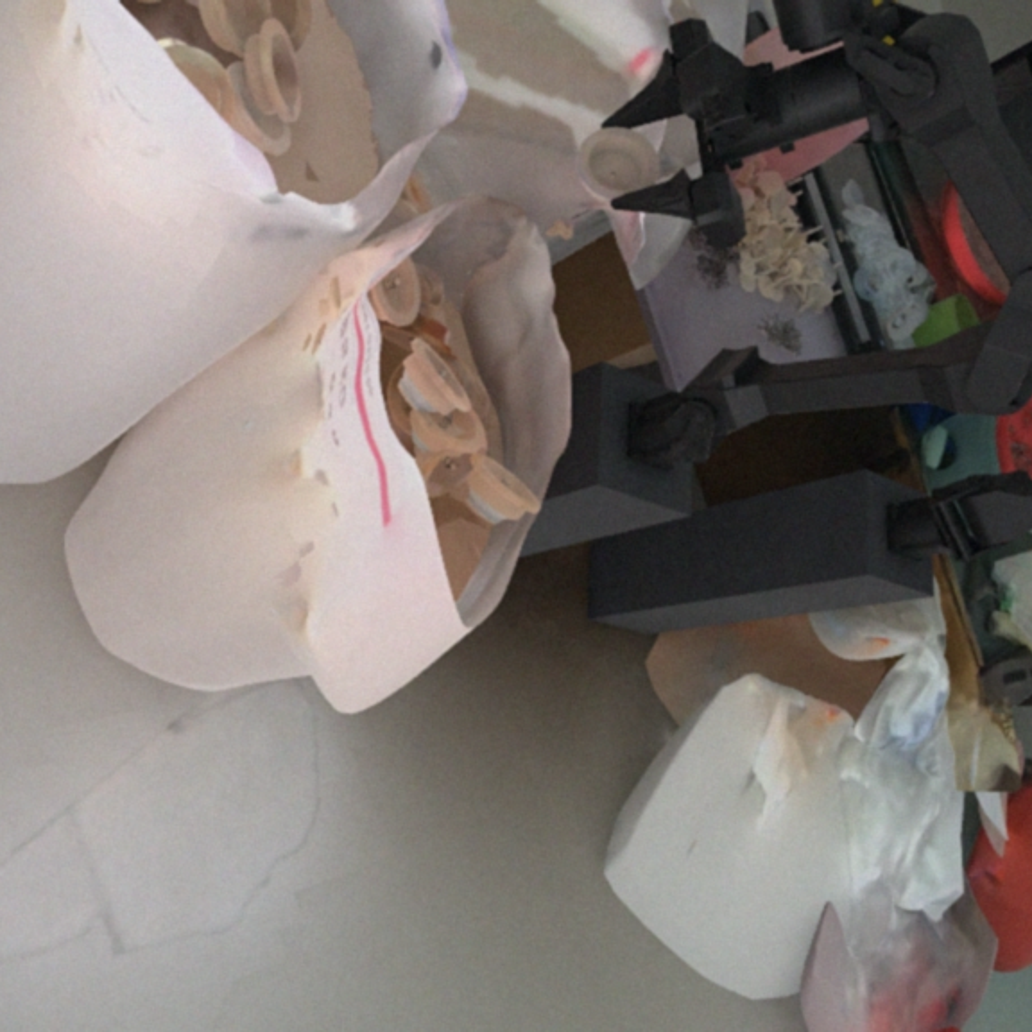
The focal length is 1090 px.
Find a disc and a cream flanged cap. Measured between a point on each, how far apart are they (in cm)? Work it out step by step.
Disc: pixel (448, 395), depth ≈ 94.0 cm
Cream flanged cap: pixel (599, 151), depth ≈ 95.2 cm
Offset across the image ≈ 25.3 cm
Depth offset = 95.2 - 94.0 = 1.2 cm
Distance = √(offset across the image² + depth offset²) = √(25.3² + 1.2²) = 25.3 cm
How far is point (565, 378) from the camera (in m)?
1.065
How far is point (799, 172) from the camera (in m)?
1.527
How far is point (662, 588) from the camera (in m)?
1.639
